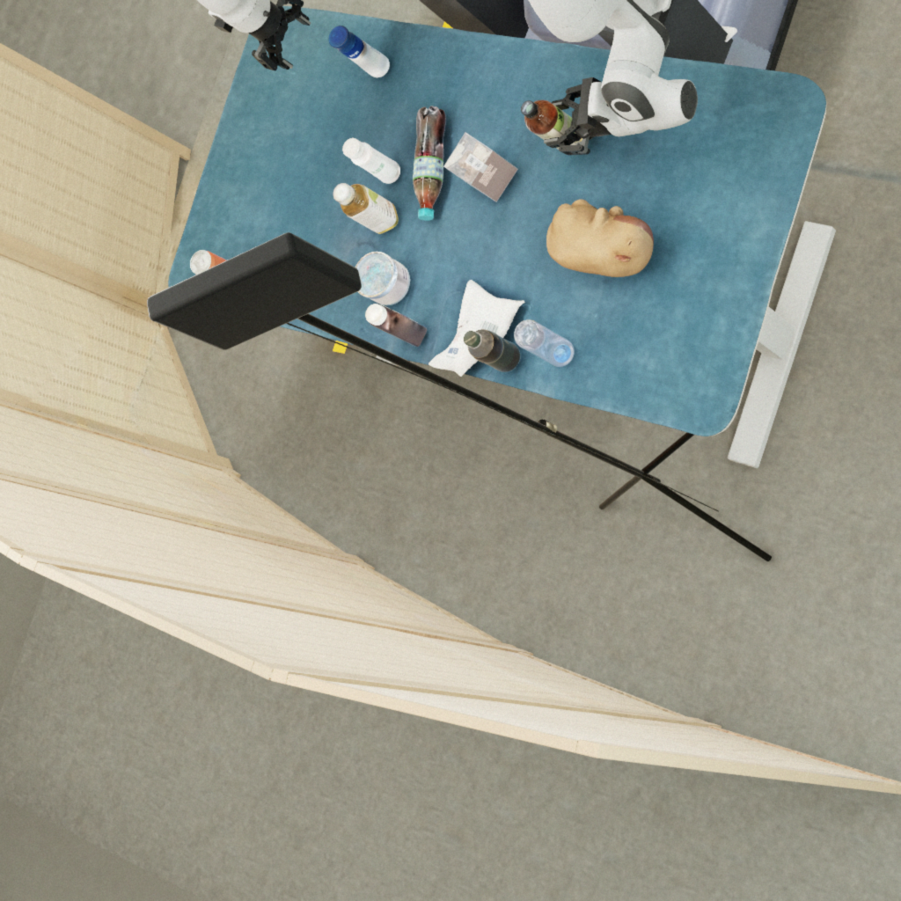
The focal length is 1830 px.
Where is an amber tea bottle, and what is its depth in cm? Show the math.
Position in the image: (373, 210)
Opposite edges: (362, 224), (379, 195)
Span in pixels = √((379 − 362)² + (224 − 195)²) = 34 px
Physical span ≈ 7.0 cm
Depth = focal length × physical span ÷ span in pixels = 1830 × 7.0 ÷ 34 = 376.8 cm
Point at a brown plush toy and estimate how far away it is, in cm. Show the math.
Position in the image: (624, 240)
Opposite edges: (548, 229), (652, 249)
Span in pixels = √((652 − 548)² + (249 − 229)²) = 106 px
Physical span ≈ 20.8 cm
Depth = focal length × physical span ÷ span in pixels = 1830 × 20.8 ÷ 106 = 359.1 cm
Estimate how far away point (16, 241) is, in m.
4.518
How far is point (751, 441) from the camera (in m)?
4.144
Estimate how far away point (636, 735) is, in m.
3.109
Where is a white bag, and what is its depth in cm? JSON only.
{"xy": [458, 361], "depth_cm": 366.3}
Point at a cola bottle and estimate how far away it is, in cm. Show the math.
Position in the image: (431, 130)
Opposite edges: (426, 207), (431, 105)
Span in pixels = √((431 − 426)² + (207 − 105)²) = 102 px
Physical span ≈ 21.5 cm
Depth = focal length × physical span ÷ span in pixels = 1830 × 21.5 ÷ 102 = 385.7 cm
